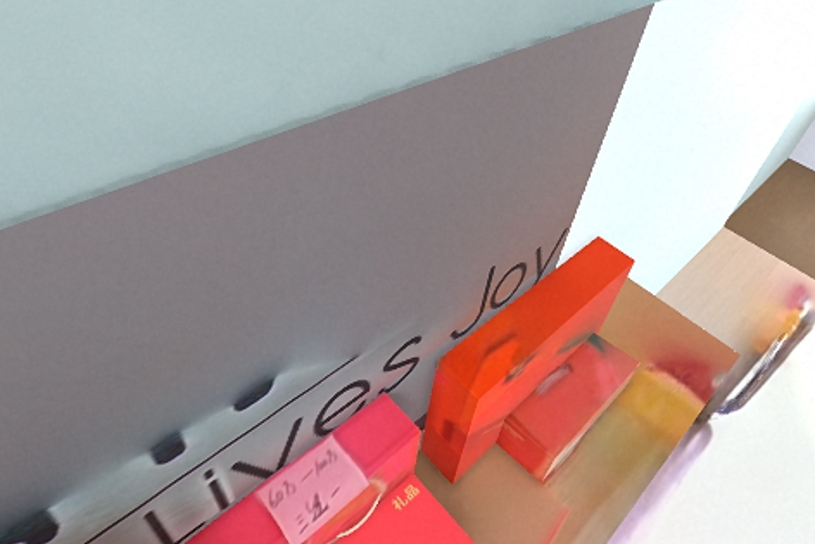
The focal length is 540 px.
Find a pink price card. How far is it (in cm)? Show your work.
Location: (311, 494)
Edge pixels: (290, 461), (333, 518)
Size in the image = sqrt((333 - 290)**2 + (518 - 461)**2) = 71 px
Physical size ~ 9.9 cm
Depth = focal length * physical size / size in the image = 540 * 9.9 / 71 = 75.3 cm
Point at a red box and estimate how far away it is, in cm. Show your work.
Location: (589, 368)
Edge pixels: (514, 460), (614, 346)
Size in the image = sqrt((614 - 514)**2 + (460 - 346)**2) = 152 px
Physical size ~ 35.8 cm
Depth = focal length * physical size / size in the image = 540 * 35.8 / 152 = 127.2 cm
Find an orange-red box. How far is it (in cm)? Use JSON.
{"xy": [520, 328], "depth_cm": 101.0}
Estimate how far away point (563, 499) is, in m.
1.129
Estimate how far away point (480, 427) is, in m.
1.015
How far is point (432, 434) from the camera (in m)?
1.085
